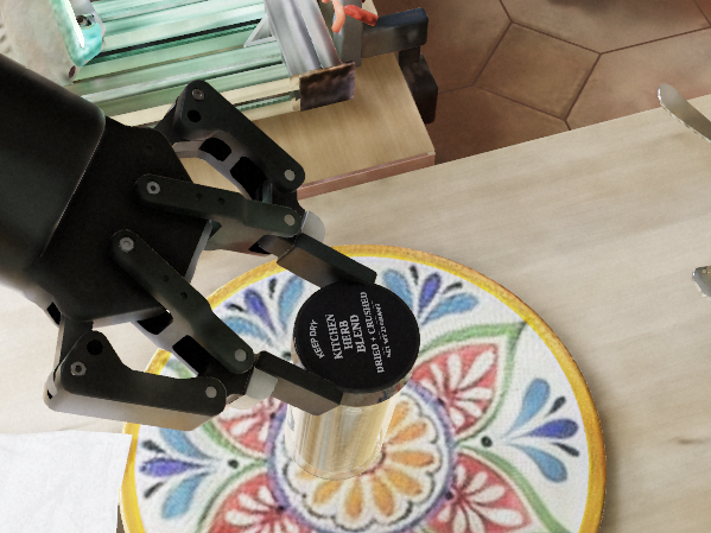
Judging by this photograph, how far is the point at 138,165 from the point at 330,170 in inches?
15.52

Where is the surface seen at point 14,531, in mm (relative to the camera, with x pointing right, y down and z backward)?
(-186, 144, -569)

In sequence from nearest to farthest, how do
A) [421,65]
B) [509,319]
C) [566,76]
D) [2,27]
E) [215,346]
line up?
[215,346] → [509,319] → [2,27] → [421,65] → [566,76]

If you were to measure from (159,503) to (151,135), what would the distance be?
0.24 m

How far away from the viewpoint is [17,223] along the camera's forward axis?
0.35m

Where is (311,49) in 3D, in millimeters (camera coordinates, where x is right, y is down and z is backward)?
(-33, -163, -789)

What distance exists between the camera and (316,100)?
79.7 cm

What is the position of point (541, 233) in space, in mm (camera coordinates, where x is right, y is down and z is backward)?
(120, -21, -677)

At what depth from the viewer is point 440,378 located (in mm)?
614

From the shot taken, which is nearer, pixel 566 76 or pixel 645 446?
pixel 645 446

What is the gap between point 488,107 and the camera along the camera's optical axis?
193.1cm

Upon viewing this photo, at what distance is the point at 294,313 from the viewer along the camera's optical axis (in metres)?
0.63

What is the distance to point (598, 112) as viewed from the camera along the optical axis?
75.76 inches

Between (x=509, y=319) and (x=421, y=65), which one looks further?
(x=421, y=65)

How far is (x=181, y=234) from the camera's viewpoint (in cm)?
39.0

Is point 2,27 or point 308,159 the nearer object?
point 2,27

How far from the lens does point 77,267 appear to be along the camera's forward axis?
36.6 centimetres

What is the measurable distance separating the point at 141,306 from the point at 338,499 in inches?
9.45

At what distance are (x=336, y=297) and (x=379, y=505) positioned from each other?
19.4 cm

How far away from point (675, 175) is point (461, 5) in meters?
1.44

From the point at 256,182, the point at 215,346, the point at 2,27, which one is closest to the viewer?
the point at 215,346

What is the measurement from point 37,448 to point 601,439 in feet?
1.04

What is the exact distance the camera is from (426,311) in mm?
631
